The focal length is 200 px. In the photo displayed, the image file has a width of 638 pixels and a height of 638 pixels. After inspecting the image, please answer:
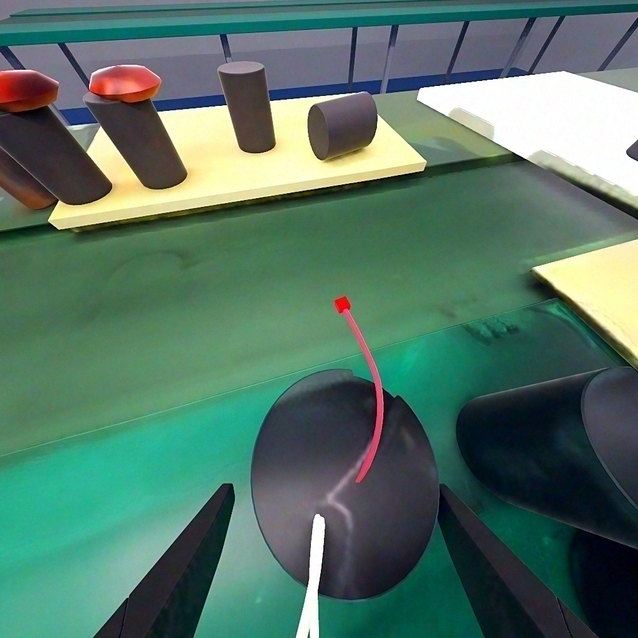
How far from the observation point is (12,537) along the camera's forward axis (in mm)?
144

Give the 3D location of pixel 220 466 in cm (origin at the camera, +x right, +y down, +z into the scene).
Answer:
(-7.8, 11.8, 16.4)

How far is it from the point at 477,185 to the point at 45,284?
0.72 meters

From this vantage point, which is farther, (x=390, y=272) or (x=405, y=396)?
(x=390, y=272)

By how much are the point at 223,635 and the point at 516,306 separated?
15.59 inches

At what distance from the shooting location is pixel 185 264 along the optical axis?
29.8 cm

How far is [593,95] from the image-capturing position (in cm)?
52.6

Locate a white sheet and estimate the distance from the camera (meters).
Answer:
(544, 126), 0.431 meters

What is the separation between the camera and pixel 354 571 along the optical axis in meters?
0.07

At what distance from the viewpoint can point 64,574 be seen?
0.445ft

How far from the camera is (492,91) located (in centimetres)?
54.2

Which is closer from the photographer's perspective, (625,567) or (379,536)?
(379,536)

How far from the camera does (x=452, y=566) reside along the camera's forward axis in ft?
0.45

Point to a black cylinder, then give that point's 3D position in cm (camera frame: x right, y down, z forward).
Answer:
[375, 466], at (2.3, 5.9, 8.2)

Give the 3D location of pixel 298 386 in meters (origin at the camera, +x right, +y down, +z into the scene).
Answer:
(-0.010, 0.032, 0.098)

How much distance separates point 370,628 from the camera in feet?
0.41

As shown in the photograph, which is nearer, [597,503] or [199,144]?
[597,503]

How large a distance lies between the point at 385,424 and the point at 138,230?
0.45m

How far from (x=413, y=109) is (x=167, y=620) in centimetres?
84.5
